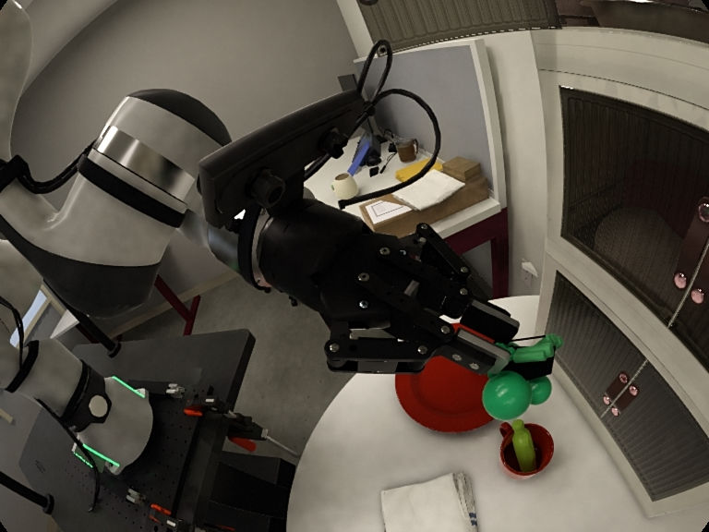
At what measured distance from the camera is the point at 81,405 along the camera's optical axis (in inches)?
11.16

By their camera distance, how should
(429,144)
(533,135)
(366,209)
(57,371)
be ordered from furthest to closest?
1. (429,144)
2. (366,209)
3. (533,135)
4. (57,371)

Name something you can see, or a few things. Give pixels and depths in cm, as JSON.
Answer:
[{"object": "clamp", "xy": [246, 427], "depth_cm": 43.4}, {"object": "toy broccoli", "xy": [533, 382], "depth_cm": 15.9}, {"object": "white printed label", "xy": [378, 211], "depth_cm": 100.2}]

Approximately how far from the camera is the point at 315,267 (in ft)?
0.598

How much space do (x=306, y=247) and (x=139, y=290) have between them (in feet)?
0.426

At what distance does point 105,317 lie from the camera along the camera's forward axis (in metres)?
0.169

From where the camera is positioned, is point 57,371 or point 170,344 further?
point 170,344

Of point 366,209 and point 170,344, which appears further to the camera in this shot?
point 366,209

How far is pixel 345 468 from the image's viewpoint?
49.9cm

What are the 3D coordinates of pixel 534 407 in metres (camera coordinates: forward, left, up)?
(0.458, -0.344, -0.270)

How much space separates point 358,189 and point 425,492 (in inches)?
49.35

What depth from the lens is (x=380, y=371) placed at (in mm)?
170

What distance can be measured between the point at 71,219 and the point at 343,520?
0.595 metres

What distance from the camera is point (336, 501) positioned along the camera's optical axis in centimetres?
45.0

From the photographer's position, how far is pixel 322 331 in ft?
6.057

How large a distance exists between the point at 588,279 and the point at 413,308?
0.307 m

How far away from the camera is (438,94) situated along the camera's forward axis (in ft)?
3.313

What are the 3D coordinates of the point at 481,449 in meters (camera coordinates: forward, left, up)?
(0.443, -0.230, -0.333)
